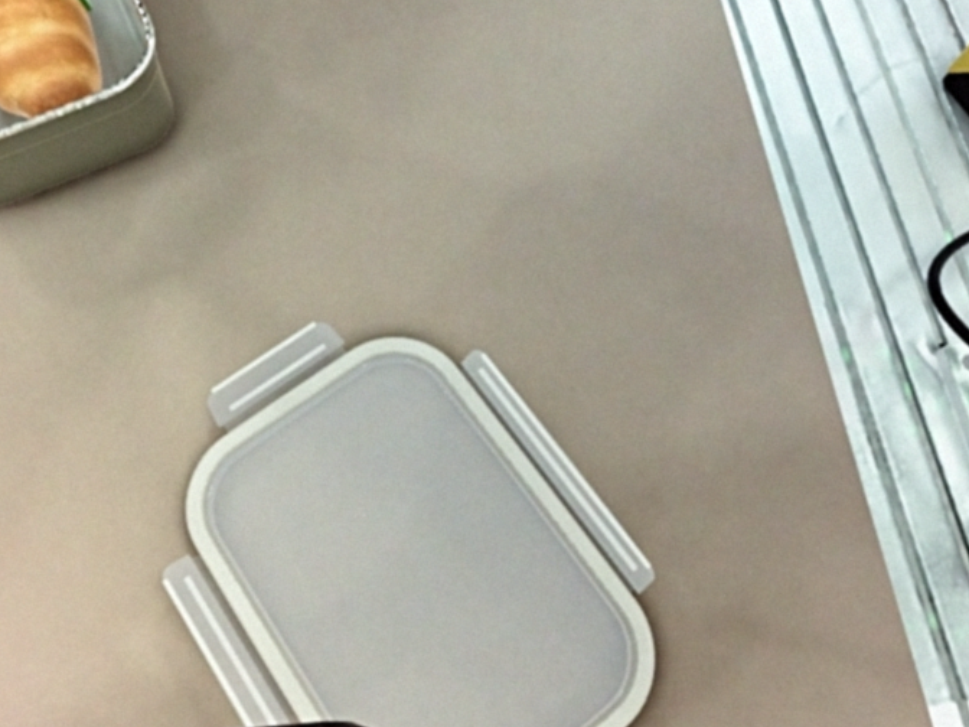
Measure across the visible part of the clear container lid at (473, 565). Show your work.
Actual size ≈ 19.2 cm
Endpoints: (187, 494), (639, 607)
Size in pixels = sqrt((639 - 187)^2 + (607 - 494)^2) = 466 px
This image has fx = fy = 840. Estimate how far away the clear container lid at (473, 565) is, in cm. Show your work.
Depth = focal length * actual size / size in pixels = 840 * 19.2 / 466 = 34.6 cm
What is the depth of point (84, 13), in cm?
41.5
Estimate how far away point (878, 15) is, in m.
0.601
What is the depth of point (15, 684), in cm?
33.9
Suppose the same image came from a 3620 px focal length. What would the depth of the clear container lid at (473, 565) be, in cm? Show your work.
Depth = focal length * actual size / size in pixels = 3620 * 19.2 / 466 = 149.2 cm
